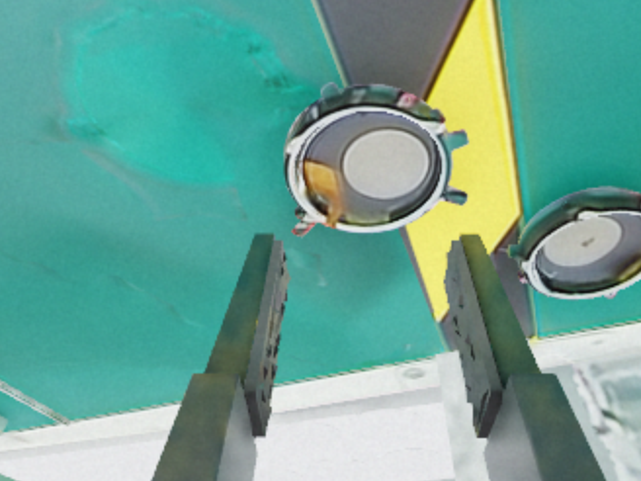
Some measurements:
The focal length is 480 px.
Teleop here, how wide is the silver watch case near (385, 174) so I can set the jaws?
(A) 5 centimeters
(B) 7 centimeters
(A) 5 centimeters

